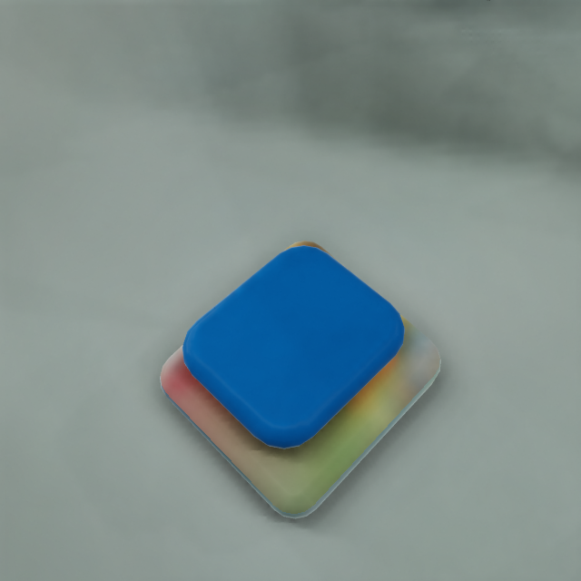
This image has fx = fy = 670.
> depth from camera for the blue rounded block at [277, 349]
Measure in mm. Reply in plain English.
It's 332mm away.
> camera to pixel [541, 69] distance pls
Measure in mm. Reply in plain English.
The camera is 450mm from pixel [541, 69].
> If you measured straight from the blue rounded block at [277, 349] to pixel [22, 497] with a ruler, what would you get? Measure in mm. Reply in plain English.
I'd say 162mm.
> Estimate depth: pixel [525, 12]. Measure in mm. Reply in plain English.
I'd say 468mm.
